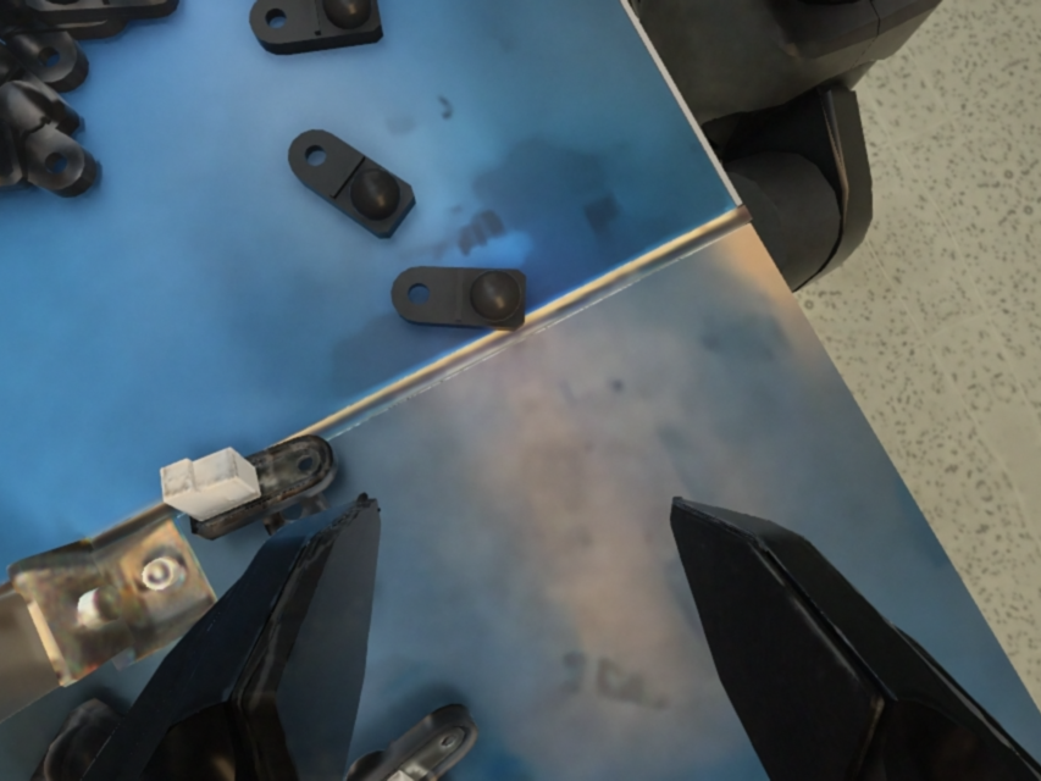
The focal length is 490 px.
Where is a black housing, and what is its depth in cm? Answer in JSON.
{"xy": [489, 308], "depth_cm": 15.2}
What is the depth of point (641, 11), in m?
0.295
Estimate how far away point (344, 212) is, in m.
0.163
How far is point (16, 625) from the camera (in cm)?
12.5
